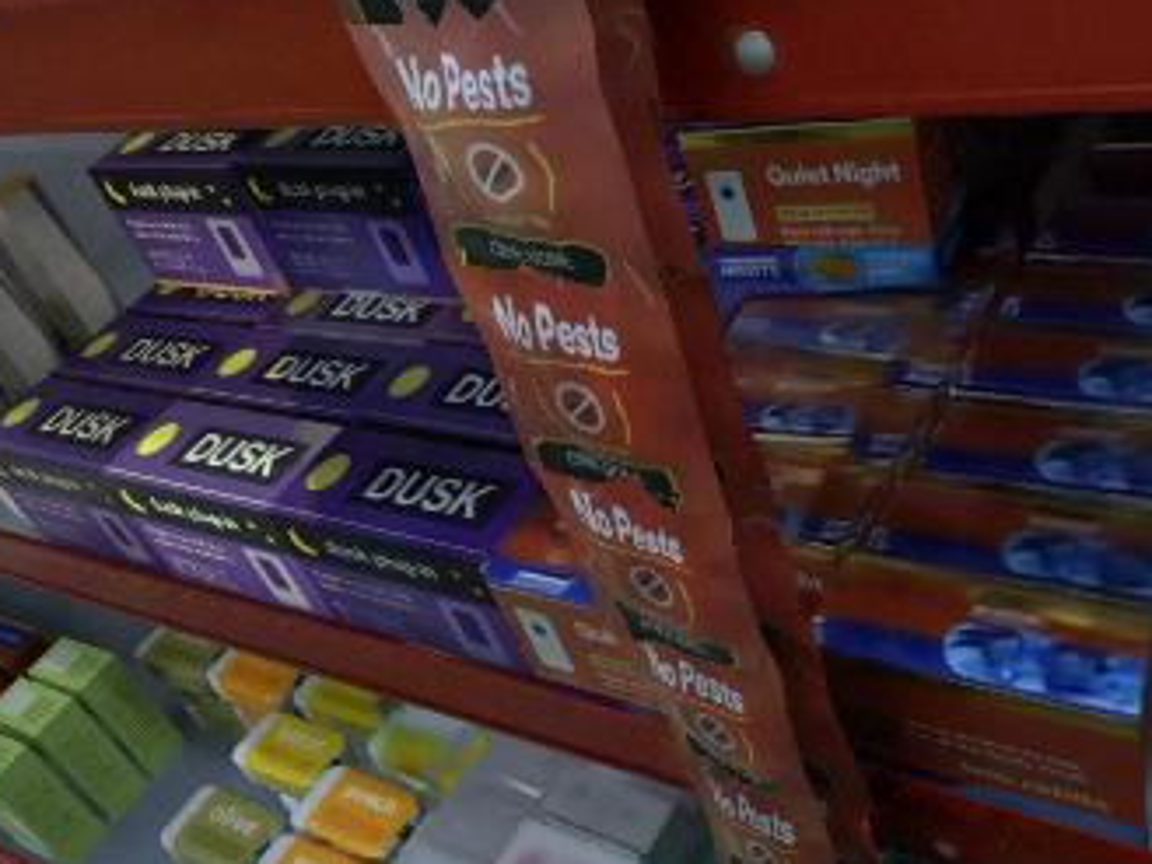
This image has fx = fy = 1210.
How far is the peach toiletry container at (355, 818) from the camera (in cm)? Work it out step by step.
Physical size ≈ 5.5 cm
Edges: (340, 849), (378, 776)
Size in pixels = √((378 − 340)² + (849 − 776)²) = 82 px
Depth = focal length × physical size / size in pixels = 1210 × 5.5 / 82 = 81.2 cm
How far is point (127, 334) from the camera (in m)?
0.75
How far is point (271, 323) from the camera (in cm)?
70.6
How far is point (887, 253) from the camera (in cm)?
54.0
